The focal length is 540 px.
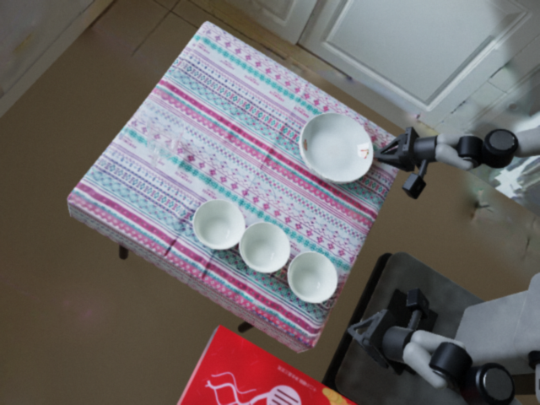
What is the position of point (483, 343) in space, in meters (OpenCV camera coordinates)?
(0.492, 0.325, 1.240)

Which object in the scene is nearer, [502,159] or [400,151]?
[502,159]

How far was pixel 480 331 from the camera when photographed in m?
1.284

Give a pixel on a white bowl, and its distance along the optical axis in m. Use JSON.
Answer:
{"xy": [319, 274], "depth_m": 1.151}

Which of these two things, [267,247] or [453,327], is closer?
[267,247]

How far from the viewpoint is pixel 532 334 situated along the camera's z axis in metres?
1.045

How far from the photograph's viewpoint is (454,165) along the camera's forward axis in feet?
3.682

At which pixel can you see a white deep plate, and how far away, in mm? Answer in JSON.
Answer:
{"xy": [332, 132], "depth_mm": 1285}

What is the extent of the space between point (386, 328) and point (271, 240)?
1.083 feet

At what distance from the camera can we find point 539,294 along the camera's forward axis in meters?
1.097

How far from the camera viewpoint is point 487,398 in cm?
78.9

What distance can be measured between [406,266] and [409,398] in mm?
378

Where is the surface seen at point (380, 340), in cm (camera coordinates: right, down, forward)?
(18.7, 23.3, 90.8)

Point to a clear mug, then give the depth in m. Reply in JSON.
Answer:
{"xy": [164, 146], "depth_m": 1.095}

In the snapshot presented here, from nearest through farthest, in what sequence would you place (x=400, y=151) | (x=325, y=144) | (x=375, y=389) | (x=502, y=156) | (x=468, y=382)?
(x=468, y=382) → (x=502, y=156) → (x=400, y=151) → (x=325, y=144) → (x=375, y=389)

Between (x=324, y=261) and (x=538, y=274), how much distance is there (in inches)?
18.02

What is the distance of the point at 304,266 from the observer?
1.149 metres

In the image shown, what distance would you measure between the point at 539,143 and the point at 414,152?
240 millimetres

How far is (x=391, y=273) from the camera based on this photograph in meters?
1.622

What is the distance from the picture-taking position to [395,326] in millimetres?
928
